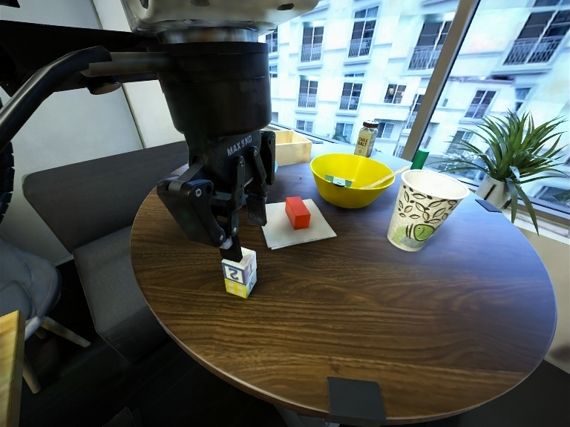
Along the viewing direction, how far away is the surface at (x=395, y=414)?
Roughly 18.9 cm.
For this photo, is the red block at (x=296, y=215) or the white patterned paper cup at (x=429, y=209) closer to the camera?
The white patterned paper cup is closest.
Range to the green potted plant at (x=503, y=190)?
Its depth is about 76.9 cm.
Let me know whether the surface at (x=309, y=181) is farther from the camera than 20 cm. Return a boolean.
true
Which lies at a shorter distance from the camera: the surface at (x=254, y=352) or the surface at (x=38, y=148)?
The surface at (x=254, y=352), by the look of it.
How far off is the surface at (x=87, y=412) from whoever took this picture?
I'd estimate 93.7 cm.
